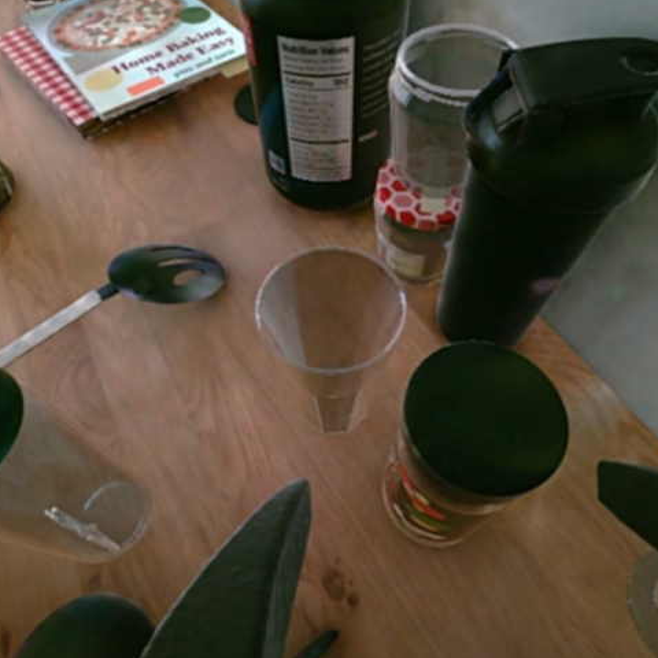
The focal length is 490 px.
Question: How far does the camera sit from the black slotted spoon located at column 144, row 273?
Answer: roughly 0.386 meters

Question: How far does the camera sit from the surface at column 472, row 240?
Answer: roughly 0.303 meters

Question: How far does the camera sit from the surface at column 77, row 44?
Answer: roughly 0.601 meters

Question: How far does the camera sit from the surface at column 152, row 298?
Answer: roughly 0.384 meters

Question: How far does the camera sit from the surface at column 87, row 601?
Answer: roughly 0.268 meters

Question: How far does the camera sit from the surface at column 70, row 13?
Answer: roughly 0.643 meters

